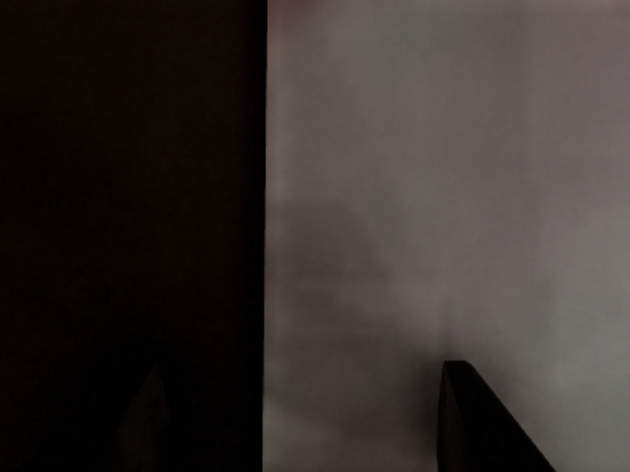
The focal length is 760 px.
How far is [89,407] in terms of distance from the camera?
0.260 feet

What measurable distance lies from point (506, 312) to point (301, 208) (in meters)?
0.03

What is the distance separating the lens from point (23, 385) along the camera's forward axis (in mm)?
103

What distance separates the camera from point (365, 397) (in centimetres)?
9.6

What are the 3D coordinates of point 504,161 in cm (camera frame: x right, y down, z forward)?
(2.3, -0.9, 9.1)

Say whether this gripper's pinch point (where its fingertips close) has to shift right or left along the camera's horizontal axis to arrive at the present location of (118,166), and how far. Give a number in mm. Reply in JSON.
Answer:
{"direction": "left", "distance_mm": 23}

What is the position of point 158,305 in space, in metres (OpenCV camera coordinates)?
(-0.020, 0.009, 0.100)

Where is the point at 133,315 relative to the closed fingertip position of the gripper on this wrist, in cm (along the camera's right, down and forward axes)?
(-2.2, -1.0, 0.5)

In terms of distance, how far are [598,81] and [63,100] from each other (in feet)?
0.21

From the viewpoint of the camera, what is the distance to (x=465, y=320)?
9.4 cm

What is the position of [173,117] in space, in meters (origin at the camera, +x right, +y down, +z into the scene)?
(-0.018, -0.015, 0.096)

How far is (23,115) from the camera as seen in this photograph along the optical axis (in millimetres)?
96

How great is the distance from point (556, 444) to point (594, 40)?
51 millimetres

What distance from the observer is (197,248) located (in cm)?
9.9

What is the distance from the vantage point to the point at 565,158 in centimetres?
9.1

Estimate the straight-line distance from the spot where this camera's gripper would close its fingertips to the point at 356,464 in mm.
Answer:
12

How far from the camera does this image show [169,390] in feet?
0.34

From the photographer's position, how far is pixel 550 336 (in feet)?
0.31

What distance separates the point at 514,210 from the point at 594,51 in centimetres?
2.1

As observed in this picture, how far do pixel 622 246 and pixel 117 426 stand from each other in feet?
0.20

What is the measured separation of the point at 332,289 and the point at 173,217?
0.89 inches
